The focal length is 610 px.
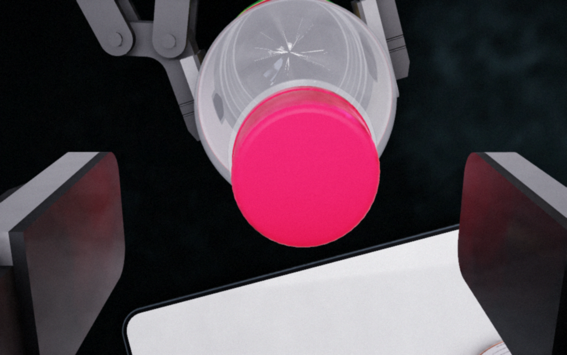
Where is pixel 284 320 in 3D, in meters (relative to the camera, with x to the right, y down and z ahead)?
(0.001, 0.087, 0.372)

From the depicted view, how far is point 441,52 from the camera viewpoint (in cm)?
37.3

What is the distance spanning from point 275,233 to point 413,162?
0.27 meters

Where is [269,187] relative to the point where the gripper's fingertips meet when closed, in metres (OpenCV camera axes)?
(-0.004, -0.004, 0.014)

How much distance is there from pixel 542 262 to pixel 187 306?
32.6 centimetres

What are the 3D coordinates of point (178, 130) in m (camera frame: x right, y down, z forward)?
(-0.067, -0.030, 0.388)

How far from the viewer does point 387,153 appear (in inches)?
14.73

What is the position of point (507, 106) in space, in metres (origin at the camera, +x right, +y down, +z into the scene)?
(0.134, -0.042, 0.367)

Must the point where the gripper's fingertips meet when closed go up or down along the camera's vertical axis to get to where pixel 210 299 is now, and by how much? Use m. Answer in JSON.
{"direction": "down", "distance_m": 0.069}

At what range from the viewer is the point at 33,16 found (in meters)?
0.40

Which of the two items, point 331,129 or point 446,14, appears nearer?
point 331,129

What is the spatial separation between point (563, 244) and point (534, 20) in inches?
13.33

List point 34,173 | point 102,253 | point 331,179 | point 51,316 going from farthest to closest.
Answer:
point 34,173, point 331,179, point 102,253, point 51,316

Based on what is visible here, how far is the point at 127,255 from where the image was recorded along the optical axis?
38.9 centimetres

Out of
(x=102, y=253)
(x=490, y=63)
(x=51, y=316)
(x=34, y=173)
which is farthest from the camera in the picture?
(x=34, y=173)

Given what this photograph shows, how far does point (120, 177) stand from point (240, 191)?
0.29 metres

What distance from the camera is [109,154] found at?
0.10m

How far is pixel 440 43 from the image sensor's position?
14.68 inches

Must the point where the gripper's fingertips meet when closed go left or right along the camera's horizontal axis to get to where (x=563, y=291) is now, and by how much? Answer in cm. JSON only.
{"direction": "right", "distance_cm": 3.0}

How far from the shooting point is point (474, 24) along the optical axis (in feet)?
1.22

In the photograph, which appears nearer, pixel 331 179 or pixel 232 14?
pixel 331 179

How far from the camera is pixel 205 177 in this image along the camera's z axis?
0.39m

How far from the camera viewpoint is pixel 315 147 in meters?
0.12

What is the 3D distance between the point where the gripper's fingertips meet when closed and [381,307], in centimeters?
27.9

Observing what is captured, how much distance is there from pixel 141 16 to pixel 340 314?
225 millimetres

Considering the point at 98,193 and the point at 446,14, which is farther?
the point at 446,14
